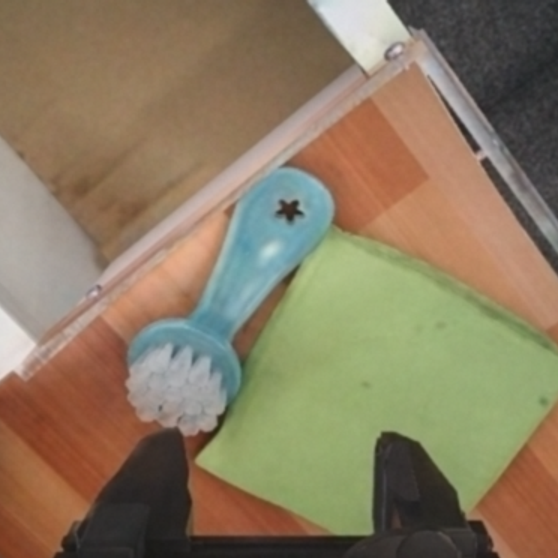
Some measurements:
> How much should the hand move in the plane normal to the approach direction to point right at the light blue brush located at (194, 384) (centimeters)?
Shift 2.9 cm to the left and 1.1 cm up.
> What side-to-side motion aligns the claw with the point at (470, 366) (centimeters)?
I'd say 6.4 cm to the right.
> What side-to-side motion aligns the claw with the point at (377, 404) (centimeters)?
I'd say 3.3 cm to the right.
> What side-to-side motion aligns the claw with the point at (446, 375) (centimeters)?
I'd say 5.7 cm to the right.
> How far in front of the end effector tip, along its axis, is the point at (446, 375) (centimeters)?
5.6 cm from the fingertips.
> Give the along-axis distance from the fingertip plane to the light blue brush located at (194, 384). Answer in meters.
0.038 m or so.
